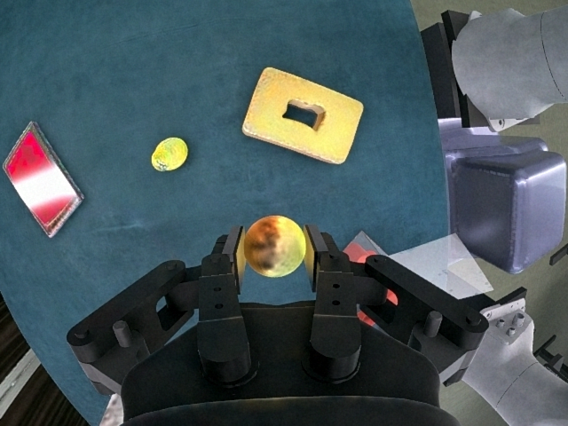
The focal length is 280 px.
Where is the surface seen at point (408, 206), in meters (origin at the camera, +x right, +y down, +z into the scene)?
(0.161, -0.009, 0.342)

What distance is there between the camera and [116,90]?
0.257m

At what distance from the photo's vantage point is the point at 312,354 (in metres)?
0.060

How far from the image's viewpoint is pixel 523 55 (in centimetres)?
19.4

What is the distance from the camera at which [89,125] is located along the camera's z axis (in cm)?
26.0

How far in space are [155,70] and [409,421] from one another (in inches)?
13.15

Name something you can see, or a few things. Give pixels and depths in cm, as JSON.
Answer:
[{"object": "red flat case", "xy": [54, 194], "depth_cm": 25.9}, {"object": "yellow ball", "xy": [273, 256], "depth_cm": 14.0}, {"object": "yellow sponge", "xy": [271, 98], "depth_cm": 25.7}, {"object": "yellow toy lemon", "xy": [176, 154], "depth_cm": 25.9}]

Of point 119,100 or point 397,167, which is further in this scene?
point 397,167

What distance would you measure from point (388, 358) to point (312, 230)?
90 millimetres

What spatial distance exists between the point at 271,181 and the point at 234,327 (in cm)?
25.1

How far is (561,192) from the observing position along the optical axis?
0.362 meters

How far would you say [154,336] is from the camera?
91 mm

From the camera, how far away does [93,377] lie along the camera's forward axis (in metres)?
0.065

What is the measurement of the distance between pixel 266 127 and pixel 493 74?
0.283 m

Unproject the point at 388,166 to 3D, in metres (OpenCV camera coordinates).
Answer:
(0.127, -0.057, 0.325)

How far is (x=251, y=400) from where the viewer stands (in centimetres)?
3.0

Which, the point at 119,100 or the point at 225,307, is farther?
the point at 119,100

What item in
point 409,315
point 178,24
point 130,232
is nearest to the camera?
point 409,315
